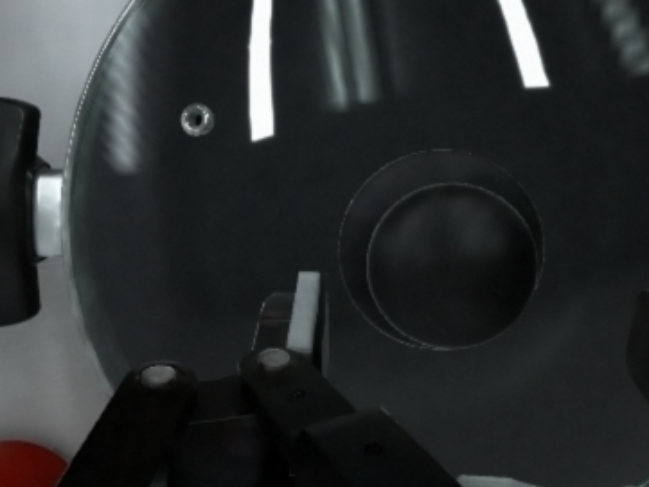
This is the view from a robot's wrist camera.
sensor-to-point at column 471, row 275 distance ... 17.6 cm
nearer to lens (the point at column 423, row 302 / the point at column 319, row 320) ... the point at column 319, row 320
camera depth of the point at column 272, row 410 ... 10.3 cm
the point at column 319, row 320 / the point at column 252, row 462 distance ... 3.1 cm
